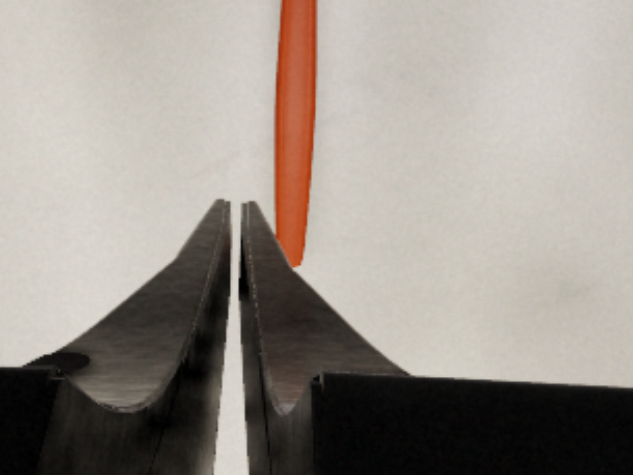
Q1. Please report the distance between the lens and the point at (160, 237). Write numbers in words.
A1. twenty-five centimetres

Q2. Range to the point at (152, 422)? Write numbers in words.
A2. six centimetres

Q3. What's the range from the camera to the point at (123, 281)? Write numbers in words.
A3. twenty-six centimetres

